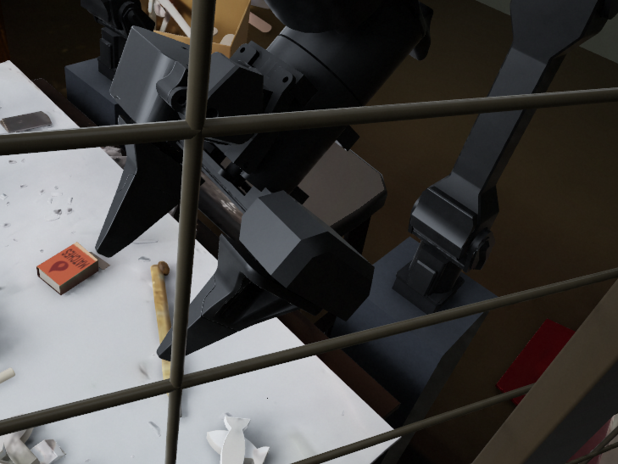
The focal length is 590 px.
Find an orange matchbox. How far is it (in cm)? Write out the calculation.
Location: (78, 257)
Endpoints: (45, 282), (93, 253)
Size in the image = sqrt((93 - 45)**2 + (282 - 253)**2) = 56 px
Physical size ~ 5.8 cm
Depth = focal length * physical size / size in the image = 590 * 5.8 / 56 = 61.1 cm
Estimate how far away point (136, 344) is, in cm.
61.1
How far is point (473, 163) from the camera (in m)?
0.587
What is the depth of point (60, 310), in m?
0.626
